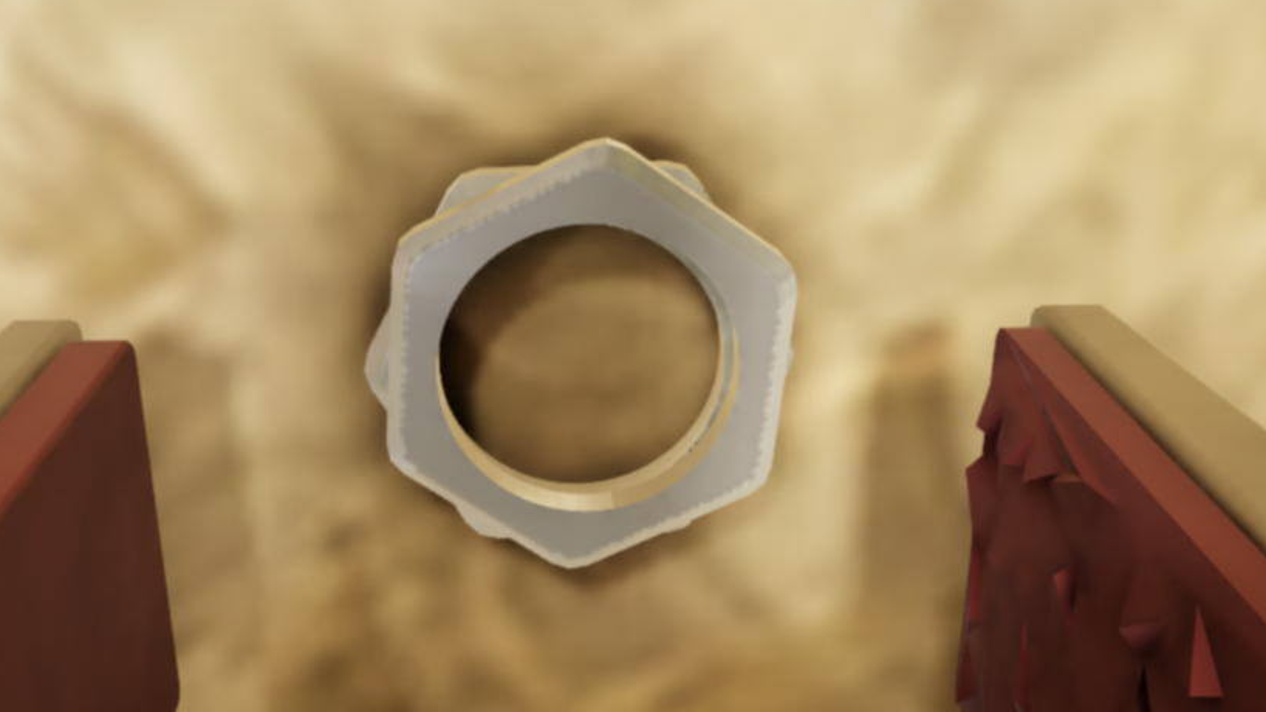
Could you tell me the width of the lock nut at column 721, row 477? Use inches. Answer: 1.1 inches
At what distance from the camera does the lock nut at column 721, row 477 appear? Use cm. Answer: 10.1 centimeters
